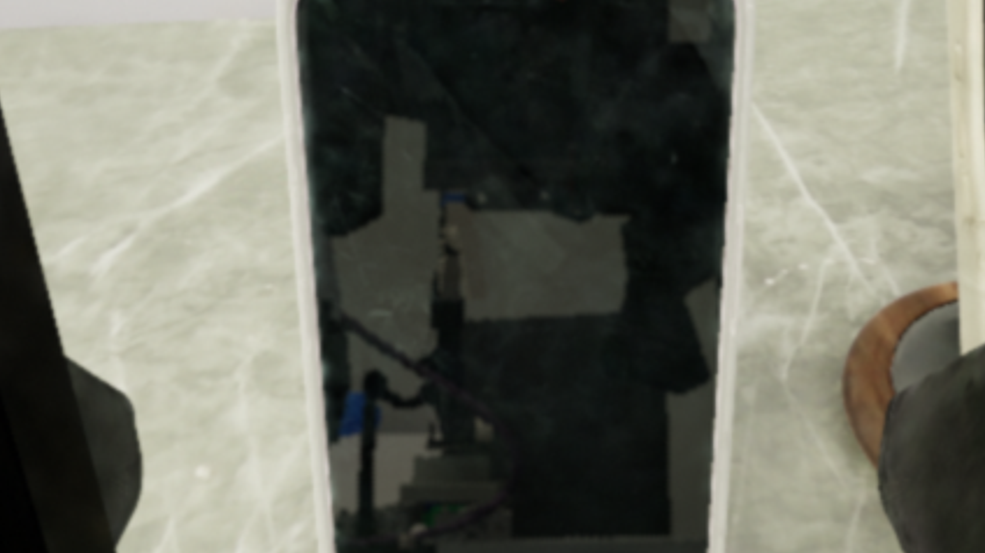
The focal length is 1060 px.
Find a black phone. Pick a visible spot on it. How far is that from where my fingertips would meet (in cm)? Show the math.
Where the fingertips would meet: at (513, 382), depth ≈ 11.9 cm
Black phone: at (570, 184), depth ≈ 17.5 cm
Forward = object depth - fingertip depth = 17.5 - 11.9 = 5.6 cm
Right of the fingertips ≈ 0.8 cm
Down from the fingertips ≈ -2.9 cm
Total distance = sqrt(forward^2 + right^2 + down^2) = sqrt(5.6^2 + 0.8^2 + (-2.9)^2) = 6.4 cm
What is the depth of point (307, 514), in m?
0.274
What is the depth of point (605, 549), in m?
0.197
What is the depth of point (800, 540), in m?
0.264
